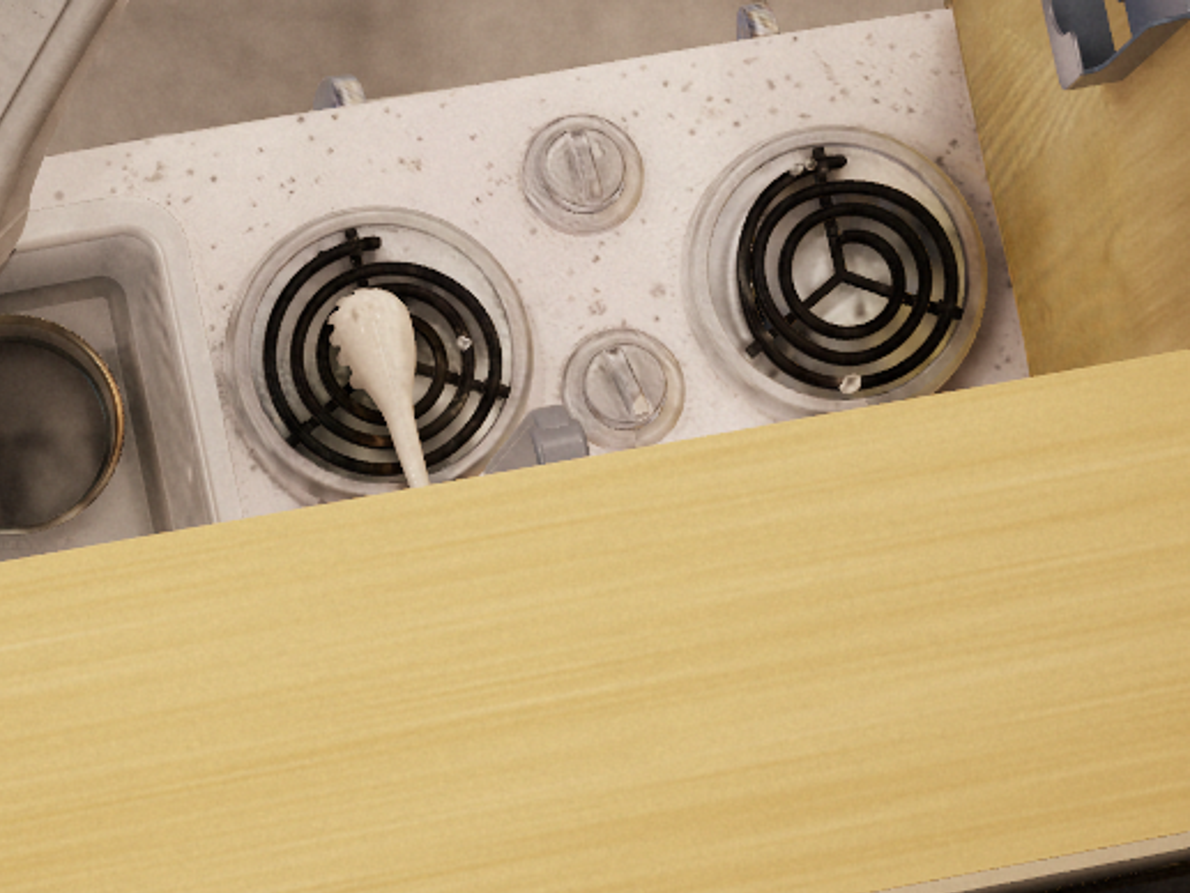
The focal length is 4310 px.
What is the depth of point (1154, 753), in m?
1.395
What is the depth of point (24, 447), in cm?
189.9
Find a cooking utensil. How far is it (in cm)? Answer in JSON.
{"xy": [360, 337], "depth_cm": 180.9}
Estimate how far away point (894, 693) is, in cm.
139.1
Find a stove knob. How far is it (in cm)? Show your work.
Pixel: (631, 383)
Edges: (582, 385), (667, 385)
Apparent size = 667 - 582 = 85 px
True size ≈ 3.7 cm
Depth = focal length * true size / apparent size = 4310 * 3.7 / 85 = 187.6 cm
